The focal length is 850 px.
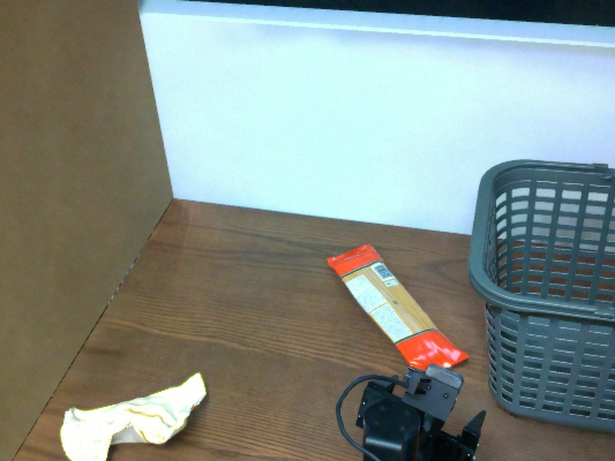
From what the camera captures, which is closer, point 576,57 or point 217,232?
point 576,57

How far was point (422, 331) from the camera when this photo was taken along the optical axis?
132.1cm

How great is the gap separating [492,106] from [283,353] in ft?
1.693

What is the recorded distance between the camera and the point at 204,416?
1.262 meters

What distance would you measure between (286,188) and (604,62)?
602 millimetres

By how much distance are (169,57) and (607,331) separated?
0.851 meters

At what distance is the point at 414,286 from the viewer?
1.449m

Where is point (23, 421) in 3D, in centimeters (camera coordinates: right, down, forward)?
(-41.5, 27.9, 123.9)

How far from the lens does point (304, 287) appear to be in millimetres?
1463

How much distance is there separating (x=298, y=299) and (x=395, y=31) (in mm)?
465

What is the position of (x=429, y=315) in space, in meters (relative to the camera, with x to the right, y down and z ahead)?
(0.199, 0.138, 1.395)

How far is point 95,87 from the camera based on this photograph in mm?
1320

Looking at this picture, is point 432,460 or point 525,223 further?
point 525,223

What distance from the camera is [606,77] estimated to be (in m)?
1.291

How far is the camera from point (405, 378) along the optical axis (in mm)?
938

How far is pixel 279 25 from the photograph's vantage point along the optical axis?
138.3 centimetres

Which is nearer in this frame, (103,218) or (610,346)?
(610,346)

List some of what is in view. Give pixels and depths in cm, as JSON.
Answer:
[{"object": "spaghetti pack", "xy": [387, 288], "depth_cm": 140.4}, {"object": "dark grey plastic basket", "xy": [552, 377], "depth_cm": 125.0}]
